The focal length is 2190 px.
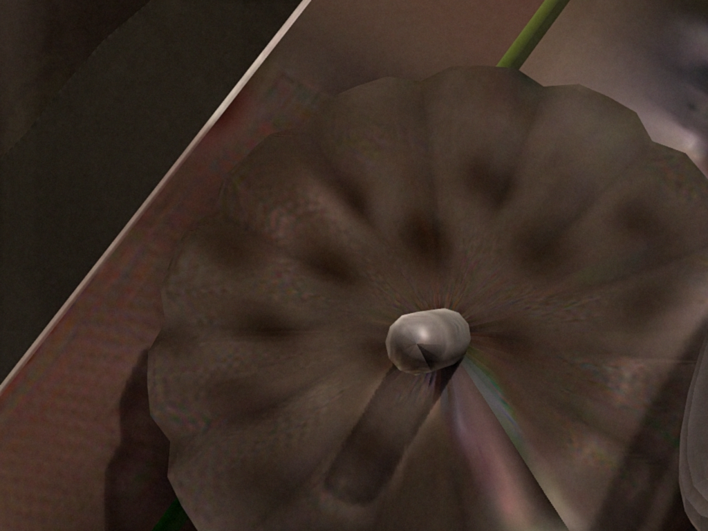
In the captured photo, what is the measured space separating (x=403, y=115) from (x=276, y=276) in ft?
0.149

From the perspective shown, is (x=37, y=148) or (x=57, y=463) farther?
(x=37, y=148)

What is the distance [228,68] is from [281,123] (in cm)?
31.2

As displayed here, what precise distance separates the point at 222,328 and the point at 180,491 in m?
0.037

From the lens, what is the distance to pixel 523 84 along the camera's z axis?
18.65 inches

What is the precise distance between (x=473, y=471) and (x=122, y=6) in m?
0.236

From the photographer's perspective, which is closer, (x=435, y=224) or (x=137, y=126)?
(x=435, y=224)

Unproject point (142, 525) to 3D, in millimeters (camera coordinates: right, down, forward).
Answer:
(-48, 59, 494)

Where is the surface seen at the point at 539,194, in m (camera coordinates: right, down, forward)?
(0.039, -0.015, 0.461)

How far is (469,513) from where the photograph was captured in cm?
43.9

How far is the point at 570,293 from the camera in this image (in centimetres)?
45.1

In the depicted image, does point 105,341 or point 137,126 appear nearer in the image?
point 105,341

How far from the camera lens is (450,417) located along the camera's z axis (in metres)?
0.444

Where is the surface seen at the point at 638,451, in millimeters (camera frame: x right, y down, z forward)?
(57, 37, 438)

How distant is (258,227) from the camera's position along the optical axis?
47.4cm

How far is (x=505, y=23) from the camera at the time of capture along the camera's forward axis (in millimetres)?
538

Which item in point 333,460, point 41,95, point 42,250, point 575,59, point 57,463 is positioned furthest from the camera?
point 42,250

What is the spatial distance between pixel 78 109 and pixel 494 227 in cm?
40.0

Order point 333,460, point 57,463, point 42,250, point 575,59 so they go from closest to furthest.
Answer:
1. point 333,460
2. point 57,463
3. point 575,59
4. point 42,250

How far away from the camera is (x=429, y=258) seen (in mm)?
459

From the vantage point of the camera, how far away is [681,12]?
553 mm

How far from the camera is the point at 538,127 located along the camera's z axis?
469mm

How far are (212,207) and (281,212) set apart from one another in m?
0.052
